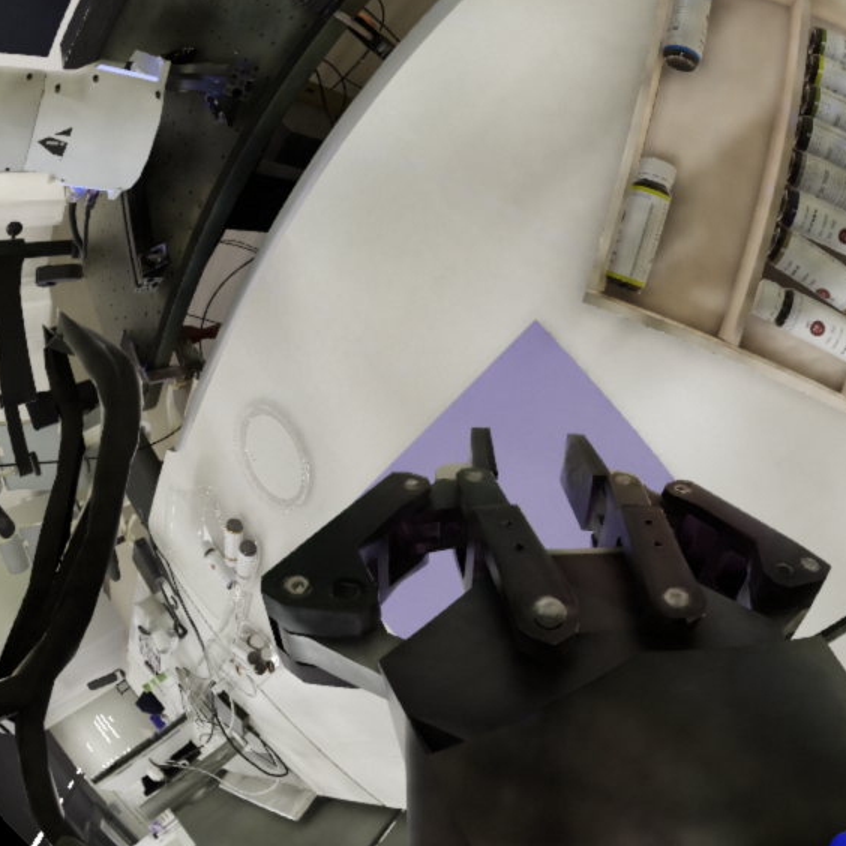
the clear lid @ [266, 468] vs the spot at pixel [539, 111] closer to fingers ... the spot at pixel [539, 111]
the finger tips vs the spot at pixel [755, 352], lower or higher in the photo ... lower
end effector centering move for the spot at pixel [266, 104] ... 20.2 centimeters left / 23.3 centimeters up
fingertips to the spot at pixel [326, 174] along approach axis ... 21.8 centimeters
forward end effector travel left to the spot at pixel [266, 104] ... 23.6 centimeters
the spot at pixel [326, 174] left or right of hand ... left
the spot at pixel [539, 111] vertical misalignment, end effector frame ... 17.6 centimeters up
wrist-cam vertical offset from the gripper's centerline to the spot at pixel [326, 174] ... 15.0 centimeters up
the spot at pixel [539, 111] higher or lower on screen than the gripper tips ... higher
